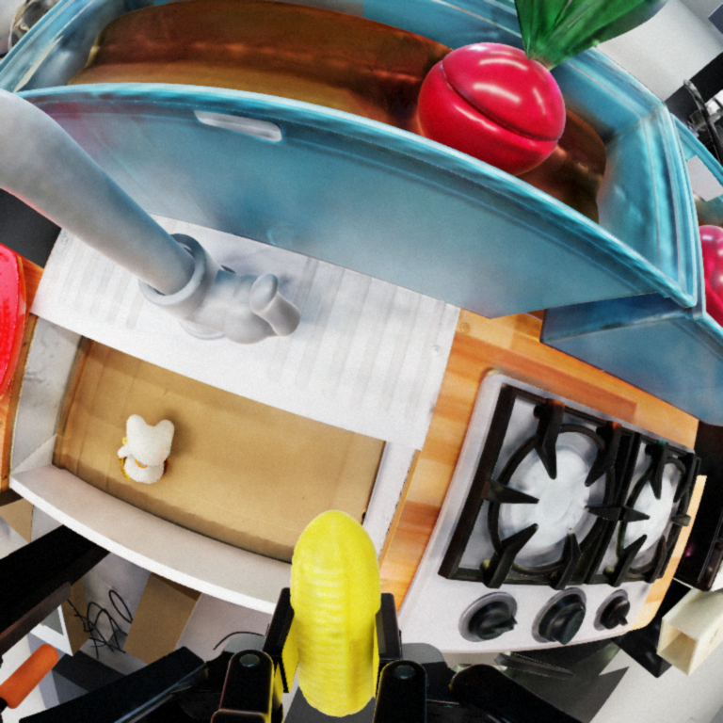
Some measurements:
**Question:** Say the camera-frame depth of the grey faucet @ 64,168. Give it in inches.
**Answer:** 2.0 inches.

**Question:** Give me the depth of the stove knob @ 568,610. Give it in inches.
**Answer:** 8.1 inches.

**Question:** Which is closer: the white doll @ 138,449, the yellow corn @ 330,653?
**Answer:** The yellow corn.

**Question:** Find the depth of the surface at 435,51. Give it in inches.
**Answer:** 3.7 inches.

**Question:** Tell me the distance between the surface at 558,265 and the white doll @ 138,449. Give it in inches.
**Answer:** 11.9 inches.

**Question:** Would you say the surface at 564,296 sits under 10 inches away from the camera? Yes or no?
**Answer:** Yes.

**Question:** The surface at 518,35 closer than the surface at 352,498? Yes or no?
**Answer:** Yes.

